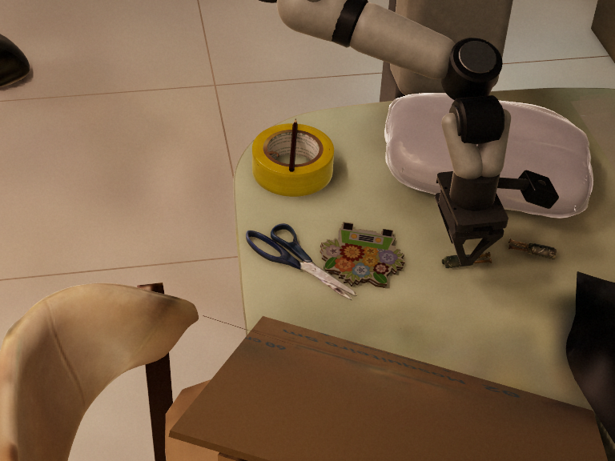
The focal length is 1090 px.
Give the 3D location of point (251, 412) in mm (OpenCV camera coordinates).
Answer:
(-52, 169, 1011)

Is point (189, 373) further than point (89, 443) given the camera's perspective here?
Yes

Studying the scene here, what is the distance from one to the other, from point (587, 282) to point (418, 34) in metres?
0.383

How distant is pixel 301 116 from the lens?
66.44 inches

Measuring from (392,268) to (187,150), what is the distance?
1.449 metres

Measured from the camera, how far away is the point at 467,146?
1.313 meters

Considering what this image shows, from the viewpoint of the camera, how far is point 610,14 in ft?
10.366

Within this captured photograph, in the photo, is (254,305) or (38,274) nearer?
(254,305)

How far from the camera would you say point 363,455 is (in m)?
0.977

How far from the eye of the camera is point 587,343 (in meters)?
1.299

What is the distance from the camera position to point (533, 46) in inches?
126.58

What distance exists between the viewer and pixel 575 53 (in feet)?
10.491

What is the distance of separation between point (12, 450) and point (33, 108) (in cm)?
179.3

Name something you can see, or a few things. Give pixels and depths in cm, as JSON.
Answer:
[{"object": "green jeep cutout", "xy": [351, 262], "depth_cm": 144.3}, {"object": "yellow tape roll", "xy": [300, 179], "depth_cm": 152.6}, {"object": "blue handled scissors", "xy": [302, 266], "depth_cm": 143.6}]

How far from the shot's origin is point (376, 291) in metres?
1.414

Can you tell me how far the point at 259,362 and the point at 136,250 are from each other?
1.417 metres

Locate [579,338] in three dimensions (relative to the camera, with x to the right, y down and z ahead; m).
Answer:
(0.328, 0.130, 1.313)

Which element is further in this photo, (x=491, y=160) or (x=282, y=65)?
(x=282, y=65)
